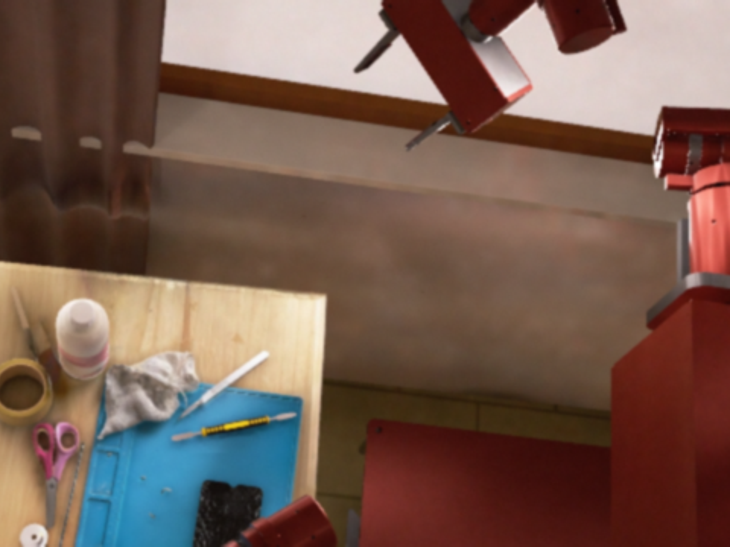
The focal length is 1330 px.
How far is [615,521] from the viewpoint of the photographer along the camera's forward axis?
145.2cm

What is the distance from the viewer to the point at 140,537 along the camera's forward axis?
1.54 m

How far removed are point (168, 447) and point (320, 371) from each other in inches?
8.35

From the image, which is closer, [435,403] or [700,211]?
[700,211]

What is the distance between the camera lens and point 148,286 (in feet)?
5.43

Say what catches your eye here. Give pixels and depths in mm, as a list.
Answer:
- yellow-black handled scraper (253, 423): 1606 mm
- blue silicone mat (233, 453): 1596 mm
- pink handled scissors (60, 458): 1550 mm
- rag (126, 388): 1589 mm
- scalpel (254, 362): 1641 mm

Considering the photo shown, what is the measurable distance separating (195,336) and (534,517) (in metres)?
0.84

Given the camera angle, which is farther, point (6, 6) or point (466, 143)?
point (466, 143)

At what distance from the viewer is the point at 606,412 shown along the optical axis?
2.62 m

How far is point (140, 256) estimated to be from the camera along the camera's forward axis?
1990 millimetres

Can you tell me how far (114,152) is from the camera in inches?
64.71

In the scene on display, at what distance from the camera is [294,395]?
1.64 metres

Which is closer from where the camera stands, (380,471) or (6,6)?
(6,6)

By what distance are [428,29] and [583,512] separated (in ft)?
3.85

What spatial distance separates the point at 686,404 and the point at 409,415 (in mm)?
1267

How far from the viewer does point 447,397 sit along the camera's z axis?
2.57 metres

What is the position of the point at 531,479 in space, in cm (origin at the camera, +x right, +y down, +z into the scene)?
(28.3, 35.0, 226.6)

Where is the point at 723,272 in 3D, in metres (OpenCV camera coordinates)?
(0.378, -0.001, 1.408)
